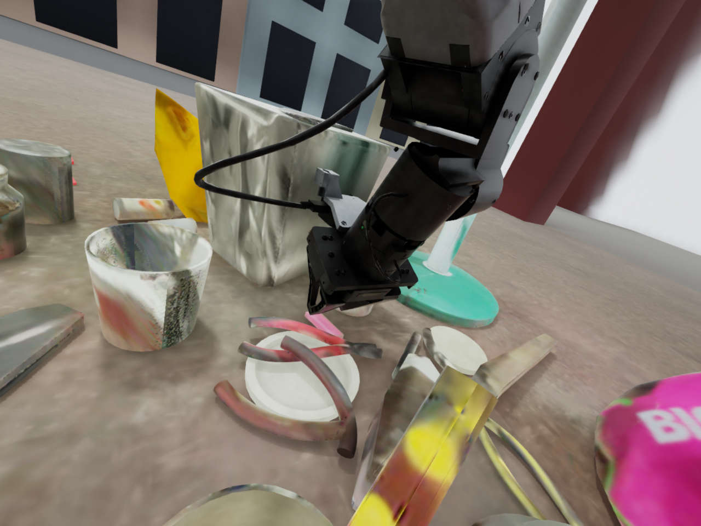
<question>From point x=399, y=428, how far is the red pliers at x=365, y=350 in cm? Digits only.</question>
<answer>10.1</answer>
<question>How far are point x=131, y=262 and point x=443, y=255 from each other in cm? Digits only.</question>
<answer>44.9</answer>
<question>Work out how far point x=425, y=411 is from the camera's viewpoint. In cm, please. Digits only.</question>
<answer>8.7</answer>
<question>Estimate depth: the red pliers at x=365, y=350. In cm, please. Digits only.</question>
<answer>30.9</answer>
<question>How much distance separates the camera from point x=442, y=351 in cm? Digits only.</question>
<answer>37.2</answer>
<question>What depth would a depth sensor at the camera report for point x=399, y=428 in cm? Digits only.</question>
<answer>21.4</answer>
